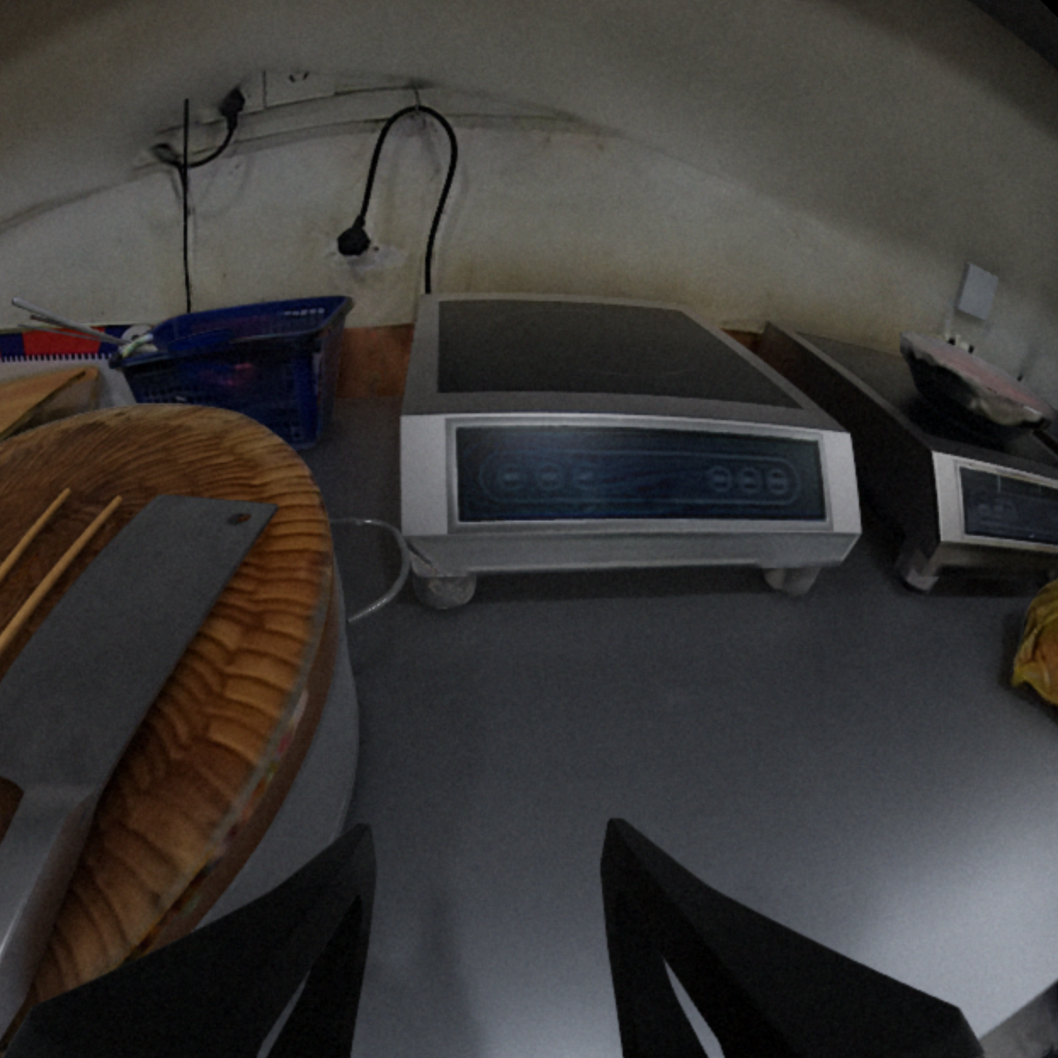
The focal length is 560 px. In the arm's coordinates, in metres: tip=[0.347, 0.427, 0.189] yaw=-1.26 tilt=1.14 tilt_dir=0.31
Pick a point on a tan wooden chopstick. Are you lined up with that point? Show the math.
Tan wooden chopstick: at (11, 562)
Spot straight below the gripper: (480, 977)
Offset right in the picture ≈ -0.283 m
Offset up in the picture ≈ 0.149 m
Picture right, in the arm's axes = (cos(yaw), sin(yaw)) = (cos(-1.26), sin(-1.26)) = (0.306, -0.952)
Picture up, in the arm's axes = (-sin(yaw), cos(yaw)) = (0.952, 0.306)
Move = offset right × picture right + offset up × picture up = -0.283 × (0.306, -0.952) + 0.149 × (0.952, 0.306) = (0.055, 0.315) m
Goal = tip + move = (0.347, 0.427) + (0.055, 0.315) = (0.402, 0.742) m
Distance to move = √(0.055² + 0.315²) = 0.320 m
Lined up (within 0.02 m)? 0.320 ≥ 0.02, so no
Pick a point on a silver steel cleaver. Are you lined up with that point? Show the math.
Silver steel cleaver: at (104, 620)
Spot straight below the gripper: (480, 977)
Offset right in the picture ≈ -0.178 m
Offset up in the picture ≈ 0.107 m
Picture right, in the arm's axes = (cos(yaw), sin(yaw)) = (cos(-1.26), sin(-1.26)) = (0.306, -0.952)
Picture up, in the arm's axes = (-sin(yaw), cos(yaw)) = (0.952, 0.306)
Move = offset right × picture right + offset up × picture up = -0.178 × (0.306, -0.952) + 0.107 × (0.952, 0.306) = (0.047, 0.202) m
Goal = tip + move = (0.347, 0.427) + (0.047, 0.202) = (0.394, 0.629) m
Distance to move = √(0.047² + 0.202²) = 0.207 m
Lined up (within 0.02 m)? 0.207 ≥ 0.02, so no
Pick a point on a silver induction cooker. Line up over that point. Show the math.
Silver induction cooker: at (585, 431)
Spot straight below the gripper: (480, 977)
Offset right in the picture ≈ 0.062 m
Offset up in the picture ≈ 0.297 m
Picture right, in the arm's axes = (cos(yaw), sin(yaw)) = (cos(-1.26), sin(-1.26)) = (0.306, -0.952)
Picture up, in the arm's axes = (-sin(yaw), cos(yaw)) = (0.952, 0.306)
Move = offset right × picture right + offset up × picture up = 0.062 × (0.306, -0.952) + 0.297 × (0.952, 0.306) = (0.302, 0.032) m
Goal = tip + move = (0.347, 0.427) + (0.302, 0.032) = (0.649, 0.459) m
Distance to move = √(0.302² + 0.032²) = 0.304 m
Lined up to begin with (within 0.02 m)? 0.304 ≥ 0.02, so no
